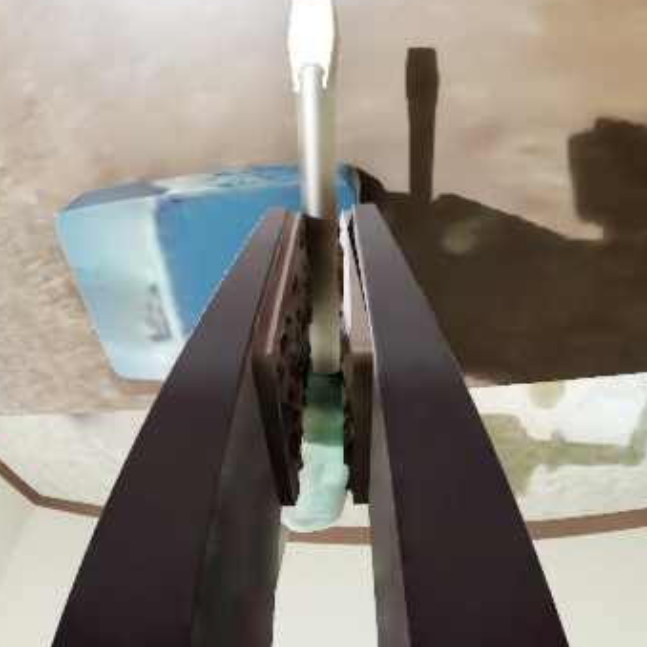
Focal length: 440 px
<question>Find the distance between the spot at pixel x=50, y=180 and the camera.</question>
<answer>12.7 centimeters, roughly.</answer>
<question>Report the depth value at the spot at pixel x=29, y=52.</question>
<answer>9.7 centimeters.</answer>
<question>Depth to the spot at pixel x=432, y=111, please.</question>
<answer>9.8 centimeters or so.</answer>
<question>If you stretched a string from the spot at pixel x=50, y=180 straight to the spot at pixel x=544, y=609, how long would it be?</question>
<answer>Looks like 16.7 centimeters.</answer>
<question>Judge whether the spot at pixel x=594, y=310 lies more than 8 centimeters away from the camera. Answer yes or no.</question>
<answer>Yes.</answer>
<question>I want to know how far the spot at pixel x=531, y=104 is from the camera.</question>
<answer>About 9.0 centimeters.</answer>
